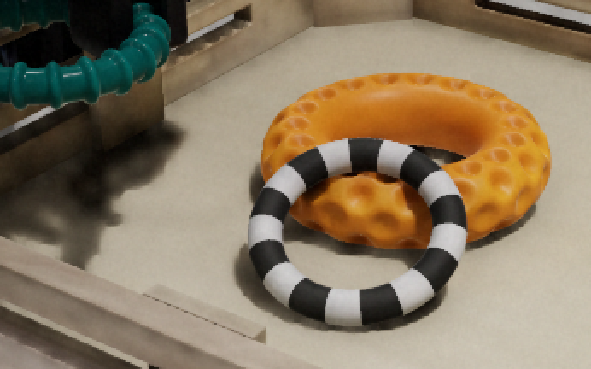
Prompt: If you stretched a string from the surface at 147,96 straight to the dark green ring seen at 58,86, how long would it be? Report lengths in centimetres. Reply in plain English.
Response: roughly 13.5 cm

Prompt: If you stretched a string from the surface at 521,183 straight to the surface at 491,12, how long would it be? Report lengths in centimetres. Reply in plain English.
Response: roughly 14.4 cm

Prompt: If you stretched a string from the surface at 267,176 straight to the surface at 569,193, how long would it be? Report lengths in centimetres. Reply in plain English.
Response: roughly 9.3 cm

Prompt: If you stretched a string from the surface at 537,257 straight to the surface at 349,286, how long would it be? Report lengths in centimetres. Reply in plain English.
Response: roughly 5.6 cm

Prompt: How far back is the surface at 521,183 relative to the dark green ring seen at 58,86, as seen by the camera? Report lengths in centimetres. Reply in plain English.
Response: 6.5 cm, approximately.

